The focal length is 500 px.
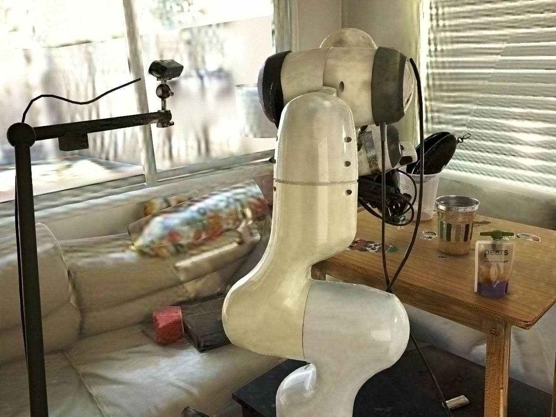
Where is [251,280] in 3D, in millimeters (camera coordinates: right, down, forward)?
(-36, 96, 671)

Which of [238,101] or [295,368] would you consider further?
[238,101]

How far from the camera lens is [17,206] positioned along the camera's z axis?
2.831 ft

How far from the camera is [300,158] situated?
0.604m

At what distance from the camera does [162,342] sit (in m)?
1.937

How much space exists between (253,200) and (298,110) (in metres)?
1.827

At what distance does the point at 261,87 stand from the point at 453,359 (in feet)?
4.382

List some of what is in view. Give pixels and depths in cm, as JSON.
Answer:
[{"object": "food pouch", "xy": [501, 257], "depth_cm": 96.6}, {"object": "multicoloured pillow", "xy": [170, 226], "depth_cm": 224.3}, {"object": "black case", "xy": [438, 145], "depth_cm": 133.1}, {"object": "silver cup", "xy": [456, 215], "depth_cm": 114.1}, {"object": "red block", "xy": [167, 316], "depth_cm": 190.5}]

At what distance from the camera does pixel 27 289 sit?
81.6 centimetres

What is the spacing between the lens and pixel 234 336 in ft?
2.223

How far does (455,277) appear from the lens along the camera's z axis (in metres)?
1.068

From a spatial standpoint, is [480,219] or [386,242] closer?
[386,242]

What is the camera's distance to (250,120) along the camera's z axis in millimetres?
2482

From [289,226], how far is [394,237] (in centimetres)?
73.8

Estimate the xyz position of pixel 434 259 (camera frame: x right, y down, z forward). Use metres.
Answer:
(0.361, 0.119, 1.160)

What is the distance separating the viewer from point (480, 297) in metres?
0.981

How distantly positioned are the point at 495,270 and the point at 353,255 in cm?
33.5

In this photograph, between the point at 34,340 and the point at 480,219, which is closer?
the point at 34,340
